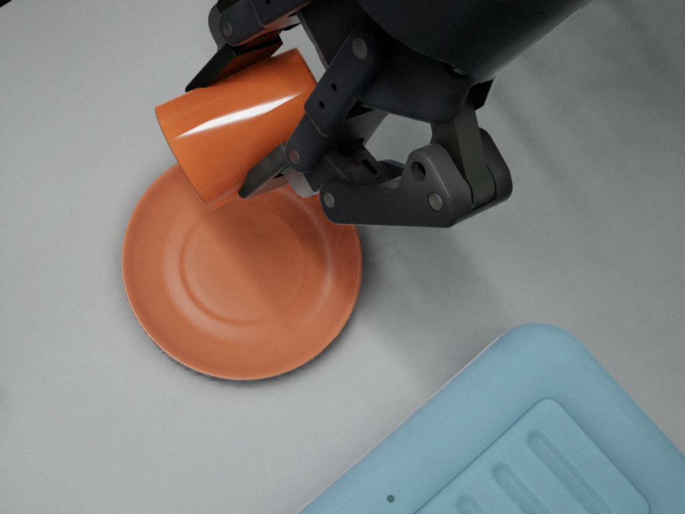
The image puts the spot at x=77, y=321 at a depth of 19.9 inches.
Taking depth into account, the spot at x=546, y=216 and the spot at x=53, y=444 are 8.9 inches apart.
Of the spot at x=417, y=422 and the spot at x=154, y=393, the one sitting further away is the spot at x=154, y=393.
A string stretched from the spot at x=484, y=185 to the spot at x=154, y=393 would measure 7.9 inches.
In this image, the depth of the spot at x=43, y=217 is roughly 20.2 inches.
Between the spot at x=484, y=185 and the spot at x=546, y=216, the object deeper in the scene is the spot at x=546, y=216.
